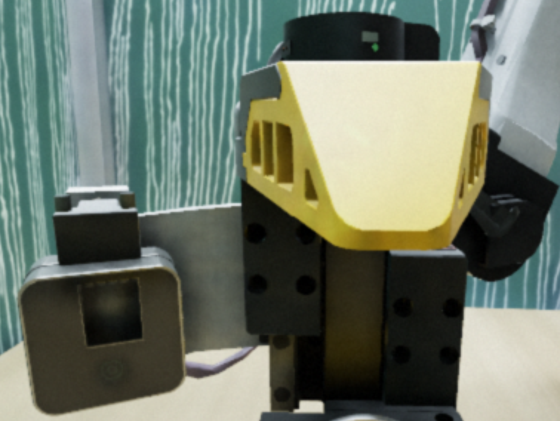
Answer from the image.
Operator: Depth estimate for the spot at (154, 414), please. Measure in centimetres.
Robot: about 38.2 cm
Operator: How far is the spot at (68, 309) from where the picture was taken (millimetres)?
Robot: about 132 mm
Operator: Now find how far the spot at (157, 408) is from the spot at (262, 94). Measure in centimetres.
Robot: about 36.3 cm
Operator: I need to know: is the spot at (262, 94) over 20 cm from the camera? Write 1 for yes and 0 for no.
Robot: 0
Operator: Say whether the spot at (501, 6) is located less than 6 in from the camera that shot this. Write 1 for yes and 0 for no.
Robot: 0
